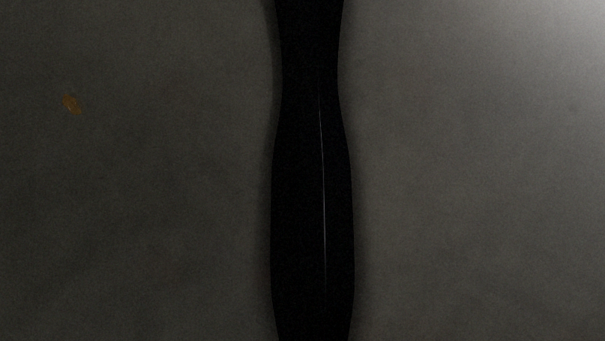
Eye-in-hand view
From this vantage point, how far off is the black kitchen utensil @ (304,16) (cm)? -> 25.3 centimetres
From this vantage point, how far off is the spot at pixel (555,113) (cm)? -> 26.6 centimetres
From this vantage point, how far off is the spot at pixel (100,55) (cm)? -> 26.8 centimetres
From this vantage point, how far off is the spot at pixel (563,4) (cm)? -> 26.0 centimetres
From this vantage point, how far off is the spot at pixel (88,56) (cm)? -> 26.8 centimetres
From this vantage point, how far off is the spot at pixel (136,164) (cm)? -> 27.4 centimetres
